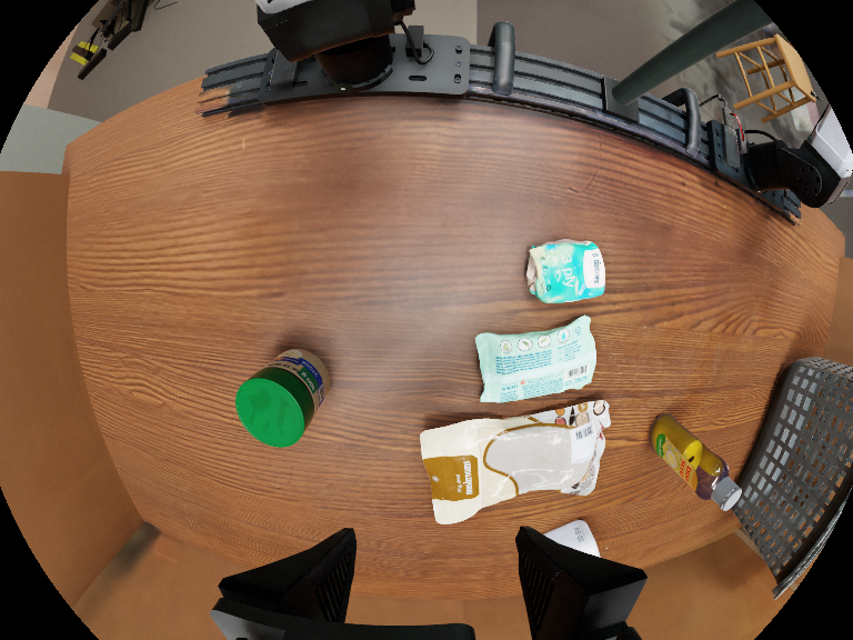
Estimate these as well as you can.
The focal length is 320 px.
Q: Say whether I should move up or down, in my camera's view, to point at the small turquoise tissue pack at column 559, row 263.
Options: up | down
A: up
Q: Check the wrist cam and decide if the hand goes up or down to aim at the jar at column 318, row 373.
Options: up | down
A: up
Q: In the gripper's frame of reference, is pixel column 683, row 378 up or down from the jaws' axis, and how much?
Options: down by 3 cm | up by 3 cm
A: up by 3 cm
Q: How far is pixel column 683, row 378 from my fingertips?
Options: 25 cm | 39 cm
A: 39 cm
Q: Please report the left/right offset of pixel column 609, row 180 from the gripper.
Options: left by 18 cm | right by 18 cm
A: right by 18 cm
